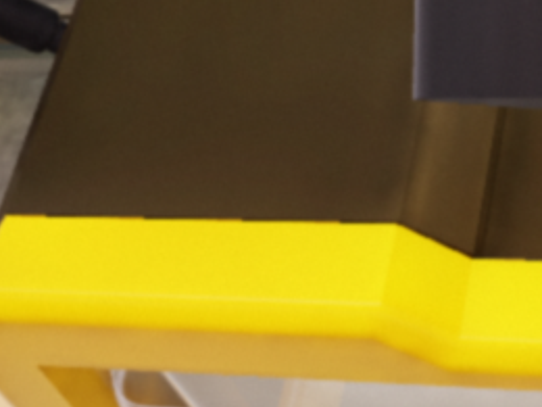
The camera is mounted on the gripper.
range to the spot at pixel [488, 203]: 21.1 cm
sensor-to-spot at pixel [511, 138] distance: 21.9 cm
camera depth of the spot at pixel [153, 86]: 22.7 cm
depth reading for the spot at pixel [86, 67]: 23.3 cm
the spot at pixel [1, 61] observed depth: 162.3 cm
the spot at pixel [19, 94] z distance from camera: 158.6 cm
the spot at pixel [251, 126] camera range: 21.7 cm
